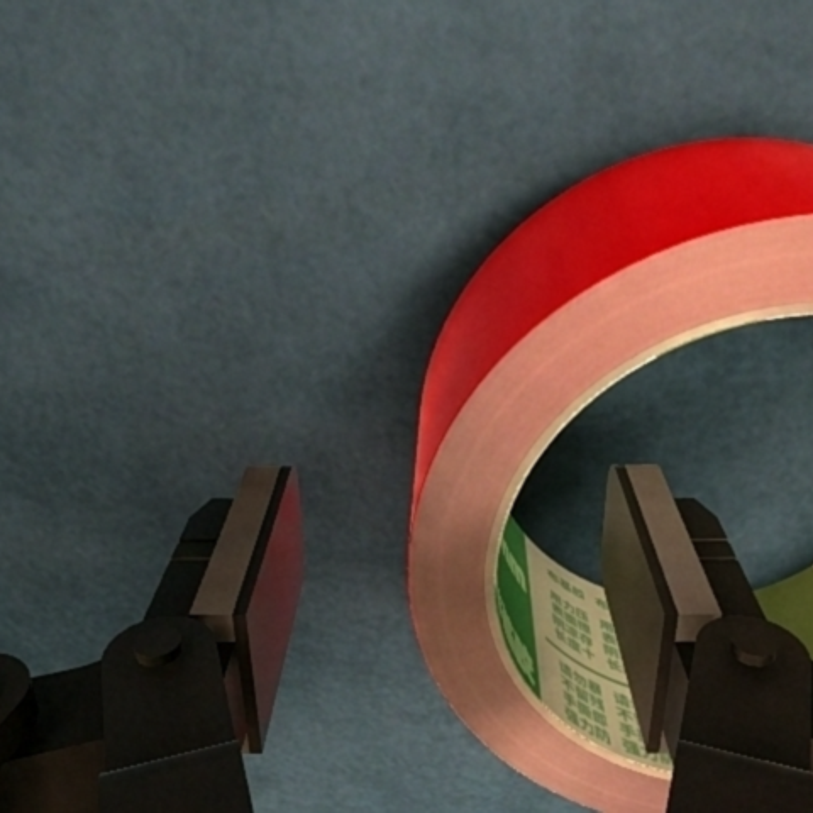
From the jaws, how far left or right is pixel (492, 51)? Use cm.
Answer: Right 0.6 cm.
To center pixel (256, 764) on the gripper's axis, what sideways and vertical motion is required? Use cm.
Answer: Left 4.4 cm, down 8.8 cm.
Where is pixel (492, 51) vertically relative to where my hand is pointing, in the wrist camera image? Use cm.
Answer: Up 6.4 cm.
